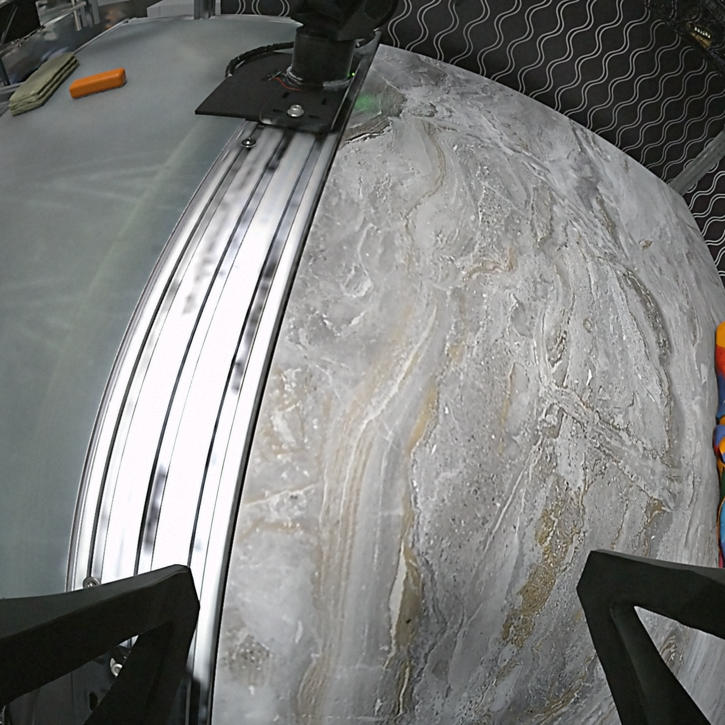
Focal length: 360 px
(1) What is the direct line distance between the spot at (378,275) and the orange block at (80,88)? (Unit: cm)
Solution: 44.0 centimeters
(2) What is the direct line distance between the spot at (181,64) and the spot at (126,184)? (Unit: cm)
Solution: 25.1 centimeters
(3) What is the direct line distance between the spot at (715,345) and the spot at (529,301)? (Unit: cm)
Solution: 37.3 centimeters
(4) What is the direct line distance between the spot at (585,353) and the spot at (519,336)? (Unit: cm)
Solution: 7.0 centimeters
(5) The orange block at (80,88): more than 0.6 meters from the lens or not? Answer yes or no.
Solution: no
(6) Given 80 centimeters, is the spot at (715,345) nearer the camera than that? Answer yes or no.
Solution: yes
